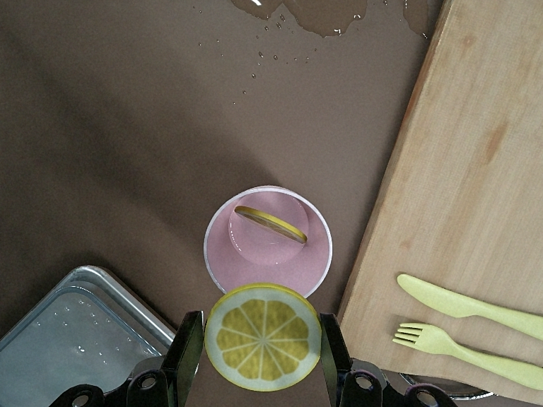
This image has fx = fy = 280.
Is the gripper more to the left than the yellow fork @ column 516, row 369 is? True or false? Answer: True.
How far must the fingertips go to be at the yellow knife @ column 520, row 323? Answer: 24.6 cm.
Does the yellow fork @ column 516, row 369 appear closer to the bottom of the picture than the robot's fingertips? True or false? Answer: True.
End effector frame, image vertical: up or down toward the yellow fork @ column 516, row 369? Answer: Down.
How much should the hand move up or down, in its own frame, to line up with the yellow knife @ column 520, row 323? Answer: Down by 6.2 cm.
